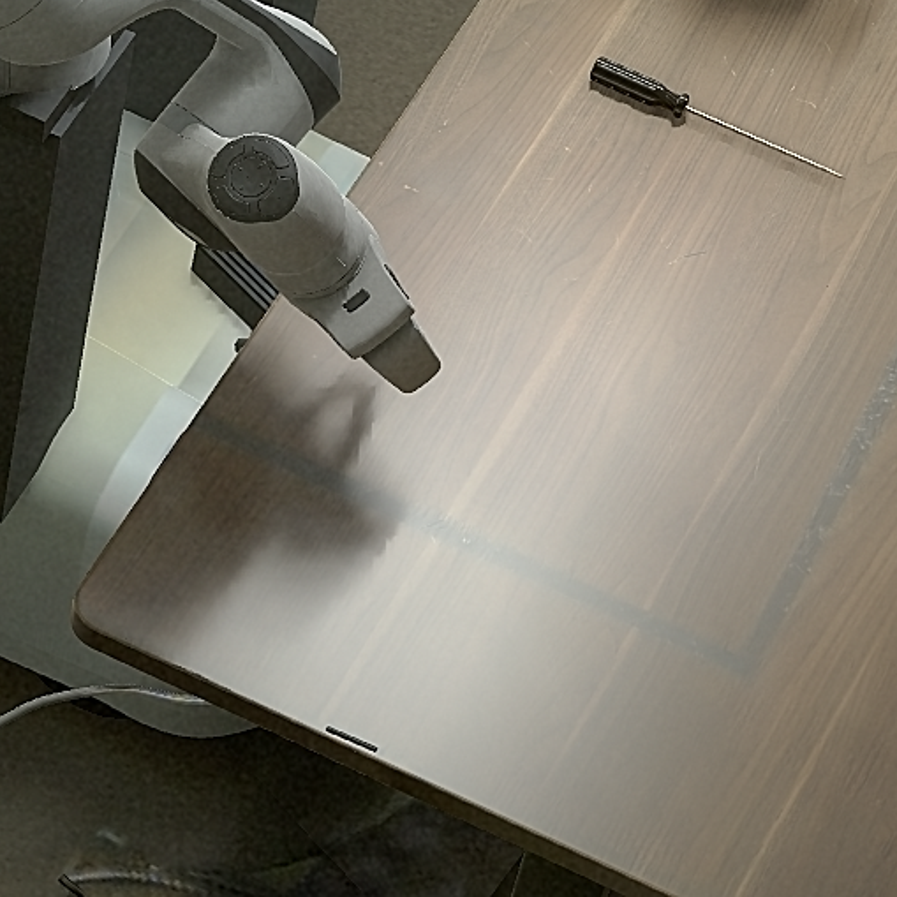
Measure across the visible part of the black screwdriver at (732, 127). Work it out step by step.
Physical size ≈ 23.8 cm
Edges: (593, 66), (845, 178)
Apparent size = √((845 − 593)² + (178 − 66)²) = 276 px
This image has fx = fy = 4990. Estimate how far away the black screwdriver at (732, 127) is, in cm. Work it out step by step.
Distance = focal length × physical size / apparent size = 4990 × 23.8 / 276 = 430.3 cm
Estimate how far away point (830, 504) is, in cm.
405.7
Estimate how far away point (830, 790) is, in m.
3.871
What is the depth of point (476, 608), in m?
3.910
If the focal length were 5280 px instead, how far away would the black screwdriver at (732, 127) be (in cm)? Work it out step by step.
Distance = focal length × physical size / apparent size = 5280 × 23.8 / 276 = 455.3 cm
